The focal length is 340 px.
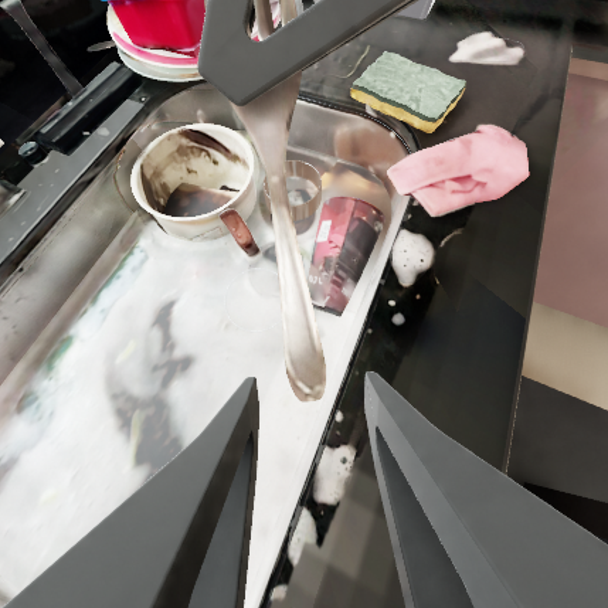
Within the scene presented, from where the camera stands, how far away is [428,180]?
13.09 inches

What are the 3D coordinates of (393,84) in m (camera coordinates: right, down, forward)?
(0.101, -0.252, 0.355)

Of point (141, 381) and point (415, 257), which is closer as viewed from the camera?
point (415, 257)

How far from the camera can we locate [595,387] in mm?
1153

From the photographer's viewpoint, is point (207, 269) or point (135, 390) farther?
point (207, 269)

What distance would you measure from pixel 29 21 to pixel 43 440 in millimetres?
433

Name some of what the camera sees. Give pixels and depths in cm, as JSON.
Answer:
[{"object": "long black bar", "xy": [115, 84], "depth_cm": 37.3}, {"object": "maroon printed cup", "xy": [340, 230], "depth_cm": 40.7}, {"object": "pink cloth", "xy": [503, 158], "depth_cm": 34.0}]

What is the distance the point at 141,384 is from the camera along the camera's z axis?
1.246 ft

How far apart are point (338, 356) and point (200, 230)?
0.221 meters

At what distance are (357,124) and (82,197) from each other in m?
0.347

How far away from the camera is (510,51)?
15.46 inches

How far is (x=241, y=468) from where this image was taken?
0.314ft

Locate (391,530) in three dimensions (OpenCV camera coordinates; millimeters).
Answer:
(21, 53, 93)

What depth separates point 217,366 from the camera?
385 millimetres

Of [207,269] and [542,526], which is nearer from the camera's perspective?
[542,526]

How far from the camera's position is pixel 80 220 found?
1.242 feet

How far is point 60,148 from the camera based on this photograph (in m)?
0.348

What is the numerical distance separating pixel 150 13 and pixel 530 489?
1.063 metres
